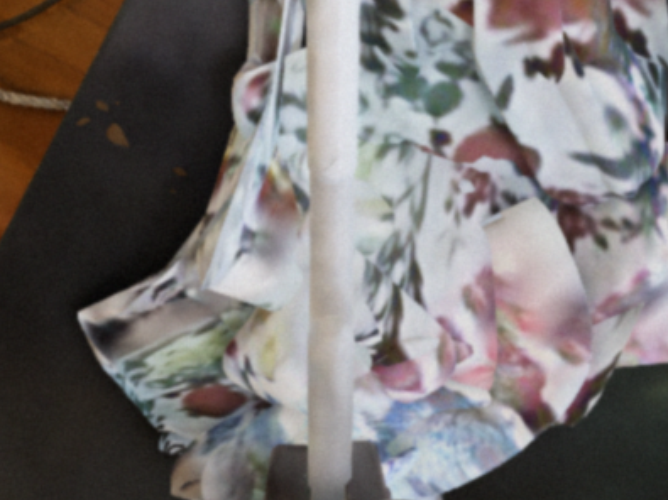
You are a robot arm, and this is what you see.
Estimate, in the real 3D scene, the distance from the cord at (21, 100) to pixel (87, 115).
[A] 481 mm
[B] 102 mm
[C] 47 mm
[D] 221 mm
A
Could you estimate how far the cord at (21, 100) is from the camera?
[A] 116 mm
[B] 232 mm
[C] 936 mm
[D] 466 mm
C
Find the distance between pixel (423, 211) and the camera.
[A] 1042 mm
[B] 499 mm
B
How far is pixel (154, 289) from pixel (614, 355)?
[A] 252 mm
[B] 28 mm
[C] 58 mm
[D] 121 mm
A
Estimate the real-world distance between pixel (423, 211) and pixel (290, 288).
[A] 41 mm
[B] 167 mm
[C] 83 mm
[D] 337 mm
C
